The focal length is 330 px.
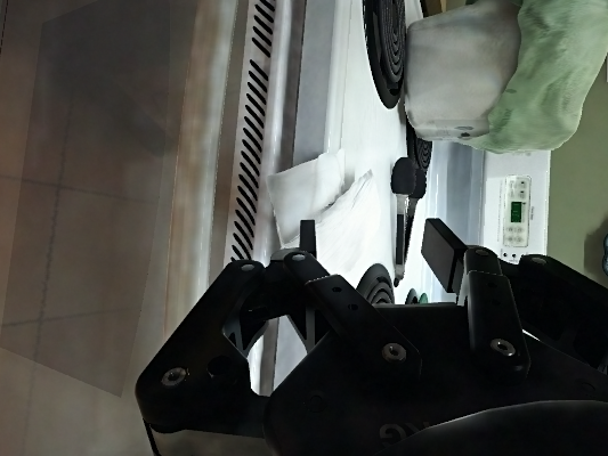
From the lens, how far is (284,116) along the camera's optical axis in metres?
0.291

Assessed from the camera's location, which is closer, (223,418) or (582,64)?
(223,418)

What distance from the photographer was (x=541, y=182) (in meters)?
0.651

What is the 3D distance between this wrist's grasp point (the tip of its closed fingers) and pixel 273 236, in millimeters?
128

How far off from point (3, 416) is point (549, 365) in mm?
613

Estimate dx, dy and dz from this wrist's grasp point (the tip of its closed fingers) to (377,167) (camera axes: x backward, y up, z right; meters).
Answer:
(-0.214, 0.074, 0.054)

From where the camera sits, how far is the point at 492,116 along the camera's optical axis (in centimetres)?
39.2

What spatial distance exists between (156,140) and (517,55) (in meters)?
0.406

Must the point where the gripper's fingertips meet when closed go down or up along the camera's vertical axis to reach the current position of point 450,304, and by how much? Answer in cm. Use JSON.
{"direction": "down", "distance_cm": 2.2}

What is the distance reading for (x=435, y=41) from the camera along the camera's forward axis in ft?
1.322

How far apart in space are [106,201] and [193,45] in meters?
0.217

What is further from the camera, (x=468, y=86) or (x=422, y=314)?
(x=468, y=86)

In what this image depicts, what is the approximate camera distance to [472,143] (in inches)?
18.58

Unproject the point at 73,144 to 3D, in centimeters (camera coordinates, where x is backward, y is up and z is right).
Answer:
(-42.6, 10.4, -28.4)

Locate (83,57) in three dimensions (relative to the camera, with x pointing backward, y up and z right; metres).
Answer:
(-0.433, 0.215, -0.276)

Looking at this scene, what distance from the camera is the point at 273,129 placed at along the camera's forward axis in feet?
0.924

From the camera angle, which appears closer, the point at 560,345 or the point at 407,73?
the point at 560,345

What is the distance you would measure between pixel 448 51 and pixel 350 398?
44.4cm

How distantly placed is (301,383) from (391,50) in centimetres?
39.5

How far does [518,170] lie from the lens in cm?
66.1

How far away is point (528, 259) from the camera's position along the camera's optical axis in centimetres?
11.5

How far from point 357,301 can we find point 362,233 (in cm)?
18.2

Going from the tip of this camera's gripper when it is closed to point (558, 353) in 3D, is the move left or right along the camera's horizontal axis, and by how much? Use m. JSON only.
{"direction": "right", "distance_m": 0.030}

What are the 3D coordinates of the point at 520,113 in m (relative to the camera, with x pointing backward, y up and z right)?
(-0.364, 0.134, 0.254)

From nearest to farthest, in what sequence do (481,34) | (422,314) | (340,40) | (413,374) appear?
(413,374) < (422,314) < (340,40) < (481,34)

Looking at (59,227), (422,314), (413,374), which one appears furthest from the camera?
(59,227)

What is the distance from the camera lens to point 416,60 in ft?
1.370
